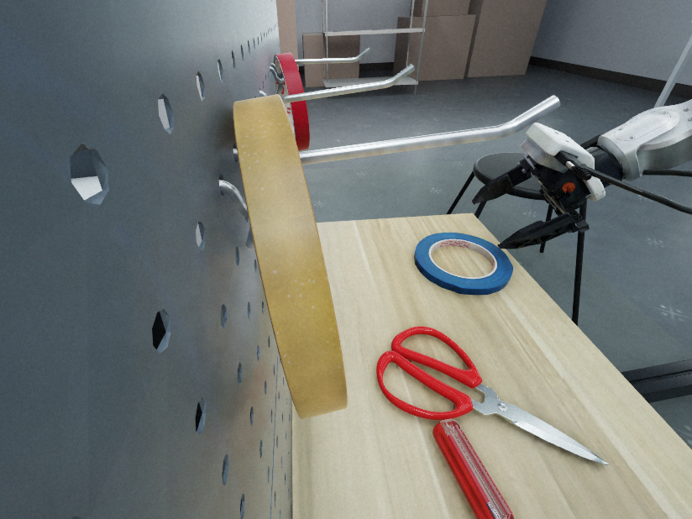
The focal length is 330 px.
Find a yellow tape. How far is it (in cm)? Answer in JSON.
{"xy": [292, 264], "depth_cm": 6.7}
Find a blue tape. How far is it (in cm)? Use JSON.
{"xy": [437, 275], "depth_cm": 39.3}
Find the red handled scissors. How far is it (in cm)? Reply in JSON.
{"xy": [456, 398], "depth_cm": 27.1}
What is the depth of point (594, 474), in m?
0.231
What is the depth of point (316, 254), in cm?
6.8
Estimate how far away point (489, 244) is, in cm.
44.1
